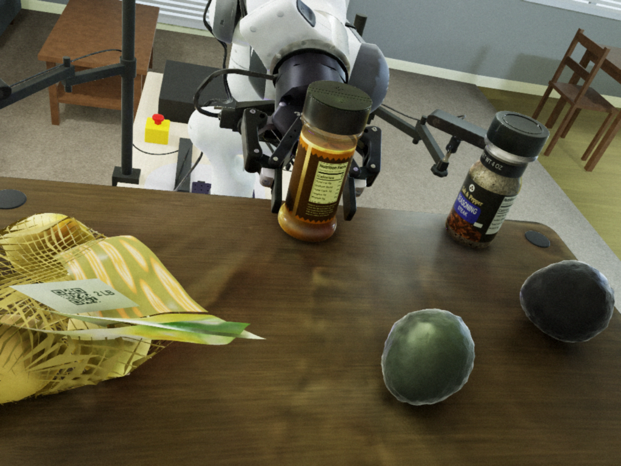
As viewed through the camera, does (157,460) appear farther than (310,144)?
No

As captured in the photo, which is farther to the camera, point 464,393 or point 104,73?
point 104,73

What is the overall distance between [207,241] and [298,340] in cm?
13.0

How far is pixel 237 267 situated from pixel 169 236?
68mm

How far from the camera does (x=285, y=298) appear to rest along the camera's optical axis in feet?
1.453

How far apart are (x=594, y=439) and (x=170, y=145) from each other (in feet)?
5.636

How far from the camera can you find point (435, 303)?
47.8 cm

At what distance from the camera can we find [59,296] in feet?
1.002

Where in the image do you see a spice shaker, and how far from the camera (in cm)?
(302, 202), 48.5 cm

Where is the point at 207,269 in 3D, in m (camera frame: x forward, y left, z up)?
(0.451, 0.086, -0.030)

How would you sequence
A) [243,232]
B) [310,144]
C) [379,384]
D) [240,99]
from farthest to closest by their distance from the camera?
1. [240,99]
2. [243,232]
3. [310,144]
4. [379,384]

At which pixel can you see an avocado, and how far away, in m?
(435, 350), 0.351 m

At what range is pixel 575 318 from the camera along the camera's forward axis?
432 mm

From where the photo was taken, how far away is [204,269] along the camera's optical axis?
44.9 cm

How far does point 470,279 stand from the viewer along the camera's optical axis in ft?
1.696

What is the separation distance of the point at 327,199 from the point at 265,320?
126mm

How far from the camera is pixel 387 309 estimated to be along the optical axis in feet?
1.506

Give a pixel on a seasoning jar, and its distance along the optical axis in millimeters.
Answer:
(481, 196), 523 millimeters

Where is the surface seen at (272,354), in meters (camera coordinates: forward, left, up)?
(0.395, 0.028, -0.089)

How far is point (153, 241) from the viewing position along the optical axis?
1.520 ft
